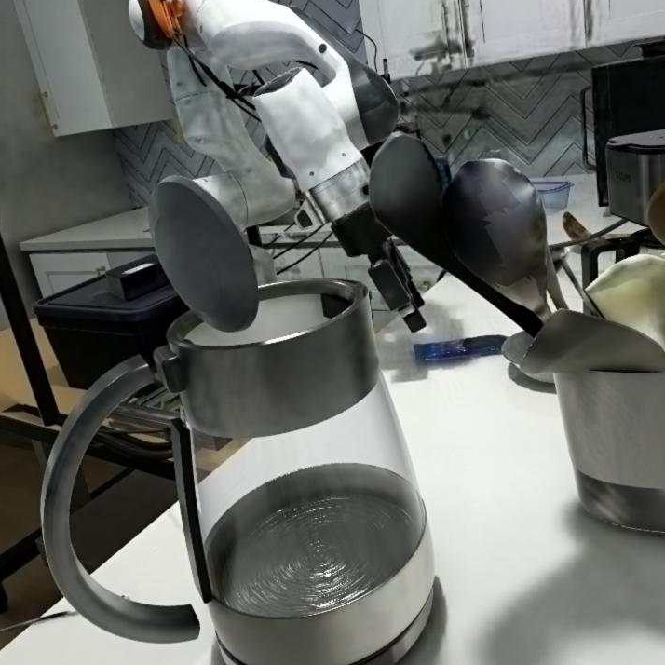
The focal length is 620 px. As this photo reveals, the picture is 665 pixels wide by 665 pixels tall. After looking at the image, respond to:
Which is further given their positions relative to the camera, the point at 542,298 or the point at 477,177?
the point at 542,298

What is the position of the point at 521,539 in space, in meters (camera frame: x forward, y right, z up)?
(0.484, 0.146, -0.159)

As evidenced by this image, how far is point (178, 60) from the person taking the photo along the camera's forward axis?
1.08m

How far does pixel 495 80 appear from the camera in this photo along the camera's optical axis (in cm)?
193.7

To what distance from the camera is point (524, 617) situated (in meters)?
0.42

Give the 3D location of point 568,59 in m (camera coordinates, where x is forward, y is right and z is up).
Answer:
(1.796, 0.722, 0.838)

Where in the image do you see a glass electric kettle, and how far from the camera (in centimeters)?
(302,418), 34.5 centimeters

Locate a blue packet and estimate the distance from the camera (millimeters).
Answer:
[429, 348], 824 millimeters

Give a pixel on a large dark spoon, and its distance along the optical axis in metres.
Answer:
(484, 227), 0.382 metres

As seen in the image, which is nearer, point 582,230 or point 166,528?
point 166,528

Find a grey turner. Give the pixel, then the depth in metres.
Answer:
[571,337], 0.385 metres

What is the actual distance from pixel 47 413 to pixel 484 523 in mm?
1030

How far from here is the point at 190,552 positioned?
0.40 meters

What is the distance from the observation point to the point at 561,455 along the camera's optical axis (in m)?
0.57

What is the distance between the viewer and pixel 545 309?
0.43 m

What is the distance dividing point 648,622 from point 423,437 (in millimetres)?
286

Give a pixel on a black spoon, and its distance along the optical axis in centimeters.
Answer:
(401, 169), 35.9 centimeters

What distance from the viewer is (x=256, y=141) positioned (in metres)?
2.53

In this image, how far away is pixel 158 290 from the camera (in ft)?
4.45

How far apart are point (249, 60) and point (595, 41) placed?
3.351ft

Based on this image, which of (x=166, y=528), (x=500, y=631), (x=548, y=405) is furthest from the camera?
(x=548, y=405)

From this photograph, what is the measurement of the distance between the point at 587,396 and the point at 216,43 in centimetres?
72.7
